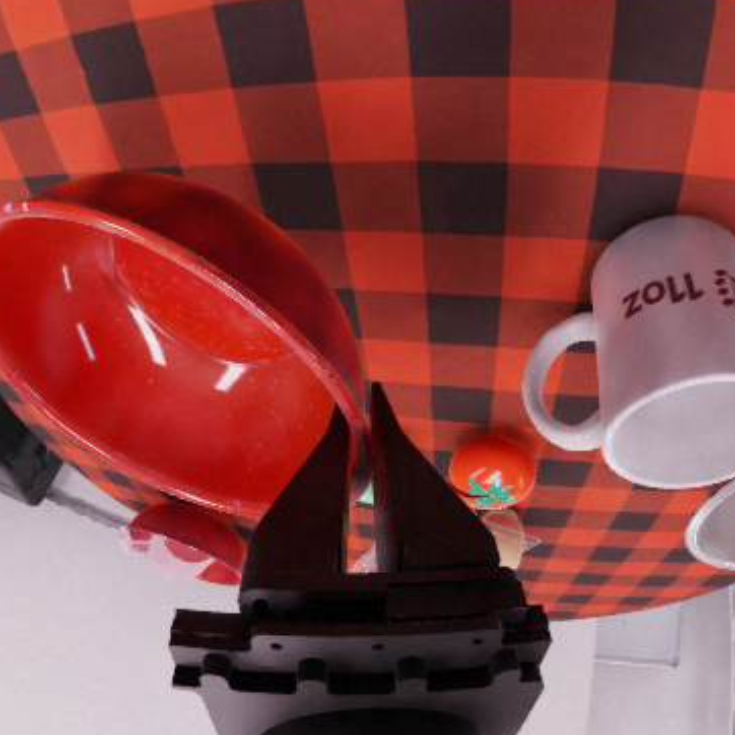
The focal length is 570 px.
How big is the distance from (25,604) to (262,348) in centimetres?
153.0

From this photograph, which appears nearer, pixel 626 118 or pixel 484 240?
pixel 626 118

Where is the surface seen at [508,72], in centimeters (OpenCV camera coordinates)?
(5.7, -11.5, 19.9)

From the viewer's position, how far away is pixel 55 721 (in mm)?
1125

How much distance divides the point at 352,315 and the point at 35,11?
242mm

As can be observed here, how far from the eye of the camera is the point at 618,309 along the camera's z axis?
22.3 cm

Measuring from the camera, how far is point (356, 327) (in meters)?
0.337

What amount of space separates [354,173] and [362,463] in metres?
0.146

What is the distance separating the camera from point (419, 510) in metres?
0.134

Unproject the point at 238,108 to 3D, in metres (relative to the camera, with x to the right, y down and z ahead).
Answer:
(-0.059, -0.117, 0.236)

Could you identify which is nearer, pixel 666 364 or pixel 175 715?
pixel 666 364

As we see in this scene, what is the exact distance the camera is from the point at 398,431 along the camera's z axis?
0.161 meters

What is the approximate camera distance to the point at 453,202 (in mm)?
255

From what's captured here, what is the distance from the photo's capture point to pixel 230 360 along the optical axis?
0.246 meters

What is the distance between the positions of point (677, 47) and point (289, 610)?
8.96 inches

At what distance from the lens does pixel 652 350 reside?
0.638 ft

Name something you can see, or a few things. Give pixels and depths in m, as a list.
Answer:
- red bowl [202, 317]: 0.228 m
- red tomato [486, 465]: 0.364 m
- white mug [656, 380]: 0.186 m
